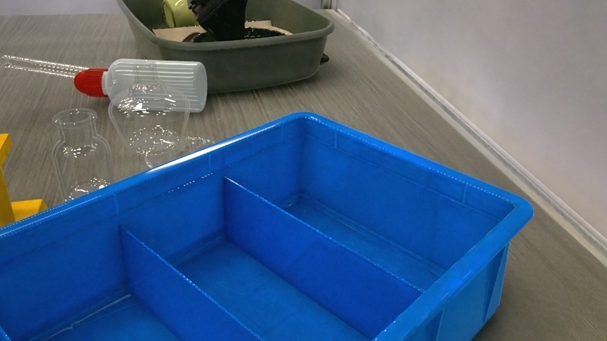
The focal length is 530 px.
* **closer: point column 161, row 245 or the small clear glass bottle near column 76, row 153:** Point column 161, row 245.
* **camera-to-point column 136, row 257 distance:** 32.3 centimetres.
* **camera depth of point column 120, row 224:** 32.7 centimetres.
